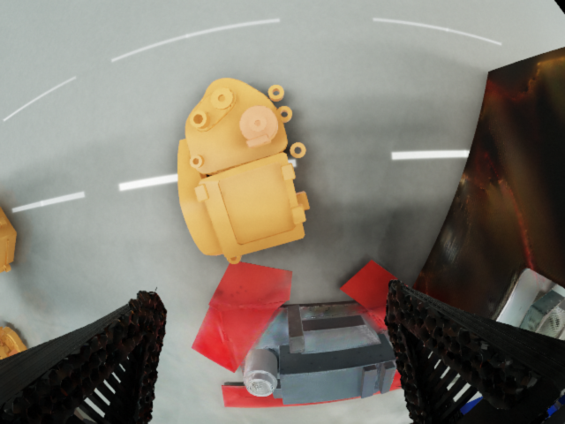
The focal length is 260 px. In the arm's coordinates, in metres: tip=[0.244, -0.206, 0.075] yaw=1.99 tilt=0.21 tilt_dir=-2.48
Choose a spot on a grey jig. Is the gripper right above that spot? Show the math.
Grey jig: at (333, 367)
Going straight down, the gripper lands at: (277, 242)
Gap right in the picture ≈ 0.034 m
Gap up in the picture ≈ -0.080 m
Picture right, in the arm's axes = (cos(yaw), sin(yaw)) = (cos(1.99), sin(1.99)) = (-0.407, 0.913)
Picture up, in the arm's axes = (-sin(yaw), cos(yaw)) = (-0.913, -0.407)
Move = gap right * picture right + gap up * picture up = 0.034 * (-0.407, 0.913) + (-0.080) * (-0.913, -0.407) = (0.059, 0.064) m
Goal = tip + move = (0.244, -0.206) + (0.059, 0.064) = (0.303, -0.142) m
Length of the move = sqrt(0.059^2 + 0.064^2) = 0.087 m
Lined up (within 0.02 m)? 0.087 >= 0.02, so no
